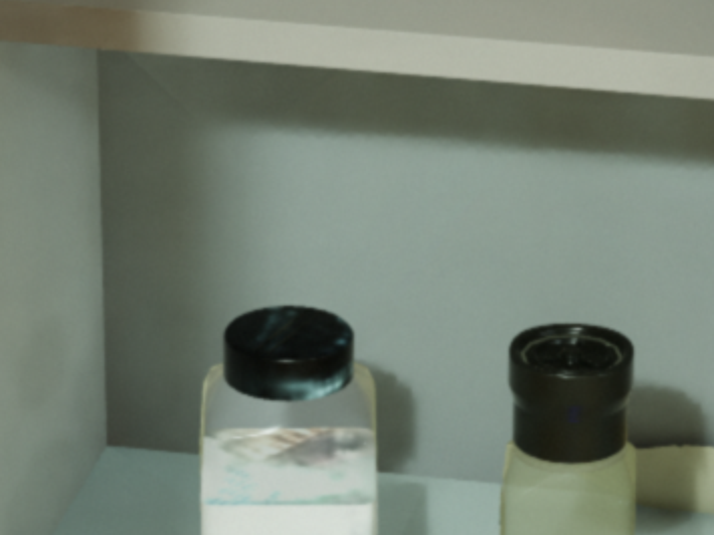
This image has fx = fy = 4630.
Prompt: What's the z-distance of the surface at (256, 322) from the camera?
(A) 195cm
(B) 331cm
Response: (A)

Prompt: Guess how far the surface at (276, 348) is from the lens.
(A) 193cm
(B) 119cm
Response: (A)

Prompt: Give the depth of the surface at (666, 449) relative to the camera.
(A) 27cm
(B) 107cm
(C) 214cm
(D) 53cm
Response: (C)

